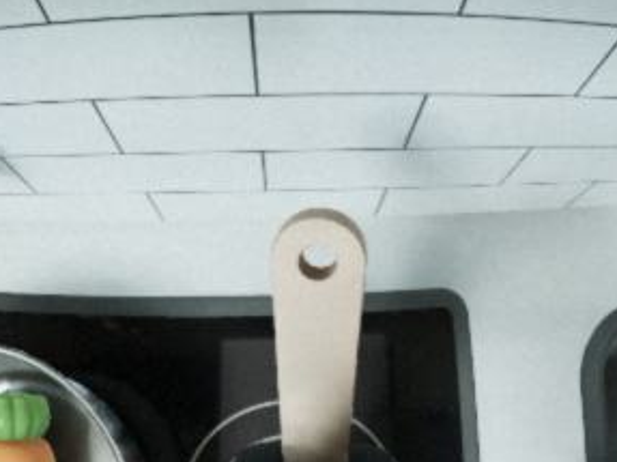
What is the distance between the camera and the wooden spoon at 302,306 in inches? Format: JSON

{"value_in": 4.6}

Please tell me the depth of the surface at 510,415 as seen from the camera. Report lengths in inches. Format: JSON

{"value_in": 9.4}

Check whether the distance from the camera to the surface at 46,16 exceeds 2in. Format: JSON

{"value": true}

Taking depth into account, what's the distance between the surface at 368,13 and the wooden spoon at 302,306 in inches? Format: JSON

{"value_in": 2.6}

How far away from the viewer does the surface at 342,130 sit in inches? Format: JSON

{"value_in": 7.1}

